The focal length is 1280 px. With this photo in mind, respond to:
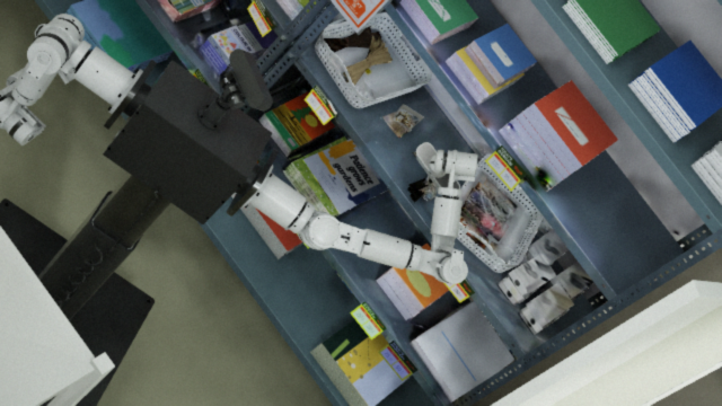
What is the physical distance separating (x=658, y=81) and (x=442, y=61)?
0.597 metres

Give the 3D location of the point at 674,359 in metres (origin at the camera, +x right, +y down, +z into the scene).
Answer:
(0.771, 0.385, 3.158)

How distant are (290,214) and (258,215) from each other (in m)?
1.107

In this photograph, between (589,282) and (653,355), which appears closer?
(653,355)

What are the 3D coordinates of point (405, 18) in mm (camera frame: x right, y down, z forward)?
(119, -491, 3412)

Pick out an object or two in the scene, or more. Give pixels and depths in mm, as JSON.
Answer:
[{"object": "white box", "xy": [543, 314], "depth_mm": 3577}]

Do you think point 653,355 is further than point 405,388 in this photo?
No

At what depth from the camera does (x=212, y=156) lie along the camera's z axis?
3.030m

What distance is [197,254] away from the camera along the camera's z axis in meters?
4.650

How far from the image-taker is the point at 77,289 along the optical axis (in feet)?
11.578

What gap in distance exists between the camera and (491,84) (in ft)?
11.127

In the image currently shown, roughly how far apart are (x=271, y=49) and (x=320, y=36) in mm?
156

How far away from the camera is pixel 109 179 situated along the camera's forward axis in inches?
180.95

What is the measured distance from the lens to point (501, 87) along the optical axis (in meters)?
3.414

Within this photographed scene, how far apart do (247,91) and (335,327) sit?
148.7 centimetres

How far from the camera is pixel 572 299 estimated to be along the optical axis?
377.0 cm

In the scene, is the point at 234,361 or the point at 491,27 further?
the point at 234,361

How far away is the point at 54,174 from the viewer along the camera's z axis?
4474 millimetres
